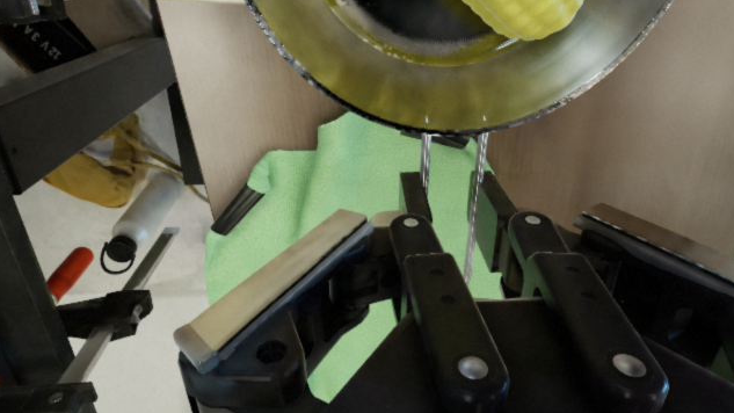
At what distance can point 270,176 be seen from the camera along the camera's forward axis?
32.9cm

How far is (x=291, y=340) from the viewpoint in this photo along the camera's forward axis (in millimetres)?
85

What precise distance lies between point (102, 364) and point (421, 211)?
4.983ft

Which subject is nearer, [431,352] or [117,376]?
[431,352]

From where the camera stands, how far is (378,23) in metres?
0.148

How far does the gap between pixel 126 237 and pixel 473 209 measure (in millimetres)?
841

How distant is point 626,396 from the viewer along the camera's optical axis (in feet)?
0.226

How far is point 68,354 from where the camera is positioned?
1.170 ft

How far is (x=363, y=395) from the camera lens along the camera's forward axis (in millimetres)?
77

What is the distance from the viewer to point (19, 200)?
1065 millimetres

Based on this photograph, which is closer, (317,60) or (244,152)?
(317,60)

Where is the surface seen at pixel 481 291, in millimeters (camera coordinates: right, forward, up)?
(102, 397, -76)

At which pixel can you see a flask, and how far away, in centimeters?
(166, 186), 101.6 centimeters

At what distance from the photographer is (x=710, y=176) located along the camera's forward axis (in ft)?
1.184

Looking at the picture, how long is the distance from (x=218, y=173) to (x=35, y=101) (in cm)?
25.8

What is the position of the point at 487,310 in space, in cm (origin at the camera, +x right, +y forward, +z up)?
(2.6, 9.6, -2.3)

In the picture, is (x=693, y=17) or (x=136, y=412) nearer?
(x=693, y=17)

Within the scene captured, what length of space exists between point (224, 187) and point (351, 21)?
21.8 centimetres
